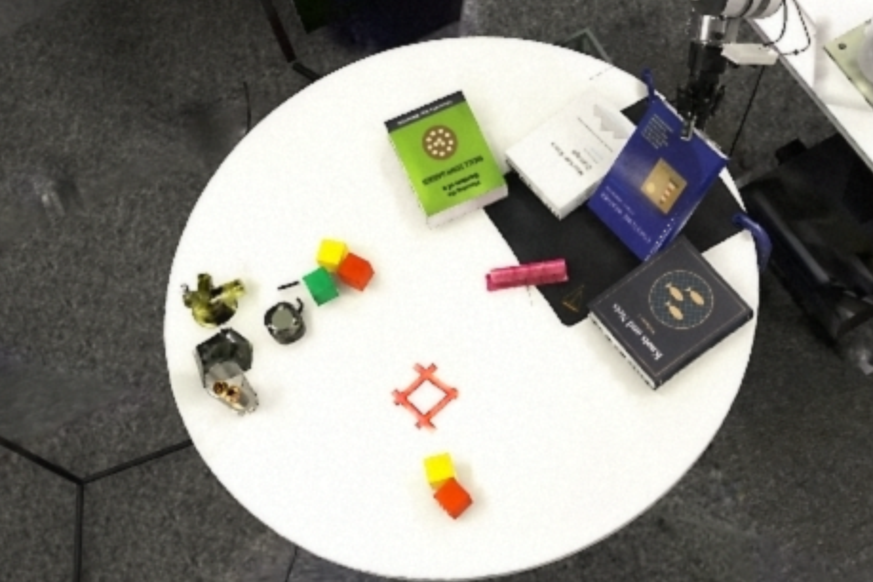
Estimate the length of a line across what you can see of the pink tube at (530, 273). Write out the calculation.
Physical size ≈ 15.7 cm
Edge pixels: (487, 280), (566, 269)
Size in the image = √((566 - 487)² + (280 - 269)²) = 80 px
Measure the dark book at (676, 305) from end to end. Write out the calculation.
Physical size ≈ 24.2 cm
Edge pixels: (618, 349), (719, 274)
Size in the image = √((719 - 618)² + (349 - 274)²) = 126 px
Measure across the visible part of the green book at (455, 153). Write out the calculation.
Physical size ≈ 17.7 cm
Edge pixels: (406, 176), (485, 140)
Size in the image = √((485 - 406)² + (176 - 140)²) = 87 px
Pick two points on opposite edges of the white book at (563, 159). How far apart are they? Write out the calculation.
Physical size ≈ 24.3 cm
Edge pixels: (530, 189), (619, 110)
Size in the image = √((619 - 530)² + (189 - 110)²) = 119 px
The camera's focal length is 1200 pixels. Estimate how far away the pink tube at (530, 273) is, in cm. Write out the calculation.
Distance = focal length · physical size / size in the image = 1200 · 15.7 / 80 = 235.5 cm
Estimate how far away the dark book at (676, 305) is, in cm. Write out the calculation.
Distance = focal length · physical size / size in the image = 1200 · 24.2 / 126 = 230.5 cm
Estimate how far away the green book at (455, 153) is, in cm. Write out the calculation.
Distance = focal length · physical size / size in the image = 1200 · 17.7 / 87 = 244.1 cm
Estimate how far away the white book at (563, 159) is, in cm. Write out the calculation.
Distance = focal length · physical size / size in the image = 1200 · 24.3 / 119 = 245.0 cm
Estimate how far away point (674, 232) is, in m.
2.30
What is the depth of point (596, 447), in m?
2.25
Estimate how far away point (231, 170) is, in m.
2.56
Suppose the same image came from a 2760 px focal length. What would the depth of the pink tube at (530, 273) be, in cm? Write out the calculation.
Distance = focal length · physical size / size in the image = 2760 · 15.7 / 80 = 541.6 cm
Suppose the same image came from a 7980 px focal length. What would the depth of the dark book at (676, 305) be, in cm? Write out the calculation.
Distance = focal length · physical size / size in the image = 7980 · 24.2 / 126 = 1532.7 cm
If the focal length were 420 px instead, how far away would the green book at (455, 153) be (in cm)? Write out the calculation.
Distance = focal length · physical size / size in the image = 420 · 17.7 / 87 = 85.4 cm
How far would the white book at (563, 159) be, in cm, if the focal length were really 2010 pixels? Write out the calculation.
Distance = focal length · physical size / size in the image = 2010 · 24.3 / 119 = 410.4 cm
